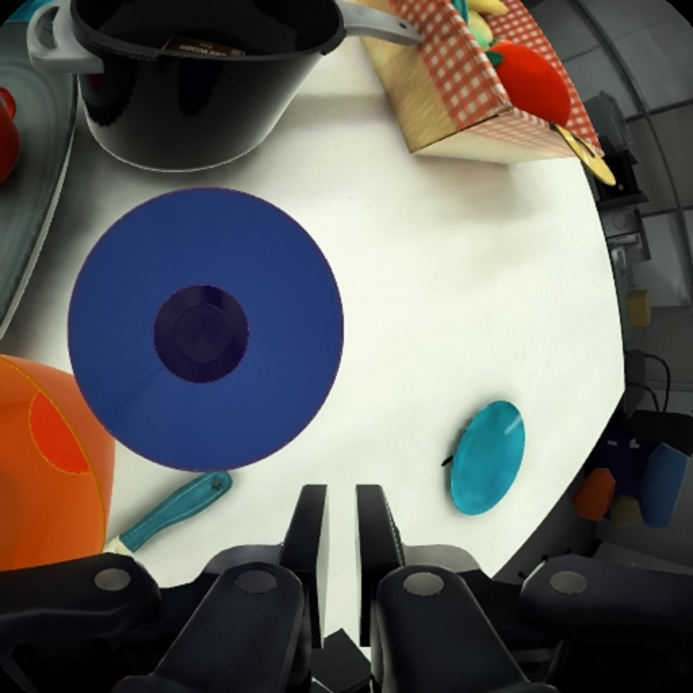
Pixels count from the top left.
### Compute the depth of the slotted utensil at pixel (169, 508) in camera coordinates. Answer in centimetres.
The camera is 13 cm from the slotted utensil at pixel (169, 508).

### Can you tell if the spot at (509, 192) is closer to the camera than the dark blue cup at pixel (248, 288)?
No.

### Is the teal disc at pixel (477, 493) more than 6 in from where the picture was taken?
Yes.

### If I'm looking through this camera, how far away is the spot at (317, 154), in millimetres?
I'd estimate 173 mm.

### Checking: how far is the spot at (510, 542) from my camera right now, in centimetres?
Around 28 cm.

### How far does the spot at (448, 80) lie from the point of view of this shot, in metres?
Roughly 0.13 m.

